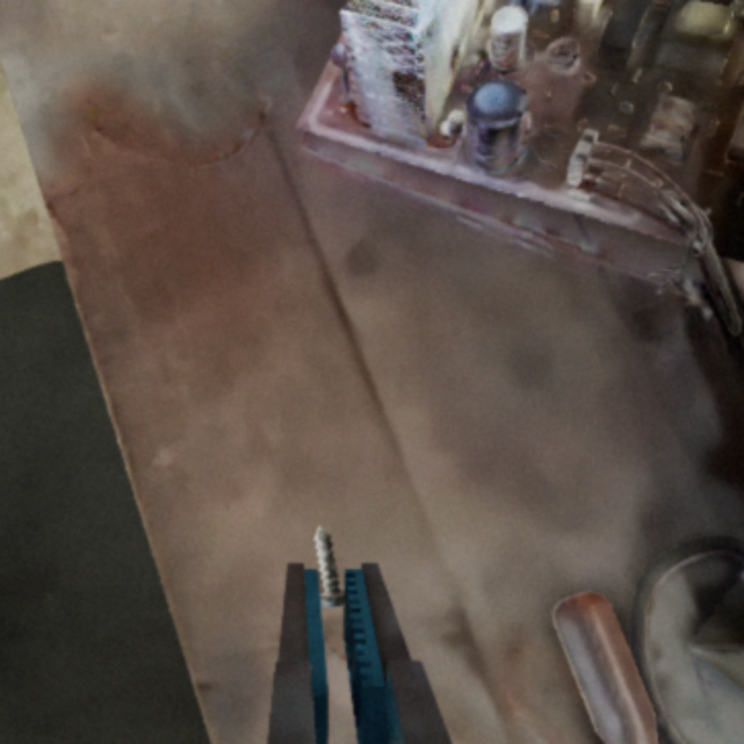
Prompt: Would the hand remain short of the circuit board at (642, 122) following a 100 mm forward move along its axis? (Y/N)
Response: Y

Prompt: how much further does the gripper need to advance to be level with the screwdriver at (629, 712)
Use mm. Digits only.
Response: 104

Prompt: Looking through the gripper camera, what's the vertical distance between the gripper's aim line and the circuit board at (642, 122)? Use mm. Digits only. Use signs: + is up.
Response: 110

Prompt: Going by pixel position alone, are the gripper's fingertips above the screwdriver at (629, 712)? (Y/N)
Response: Y

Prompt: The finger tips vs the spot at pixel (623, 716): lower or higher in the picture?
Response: higher

